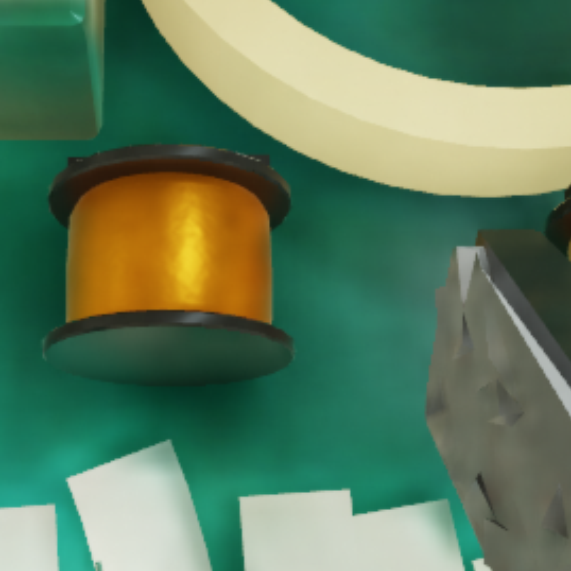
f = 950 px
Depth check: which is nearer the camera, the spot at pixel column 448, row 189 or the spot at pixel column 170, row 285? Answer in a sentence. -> Of the spot at pixel column 448, row 189 and the spot at pixel column 170, row 285, the shallower in depth is the spot at pixel column 170, row 285.
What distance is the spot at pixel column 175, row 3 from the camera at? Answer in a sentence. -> The estimated depth of the spot at pixel column 175, row 3 from the camera is 12.3 cm.
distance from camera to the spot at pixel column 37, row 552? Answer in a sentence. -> Relative to the camera, the spot at pixel column 37, row 552 sits at a depth of 10.9 cm.
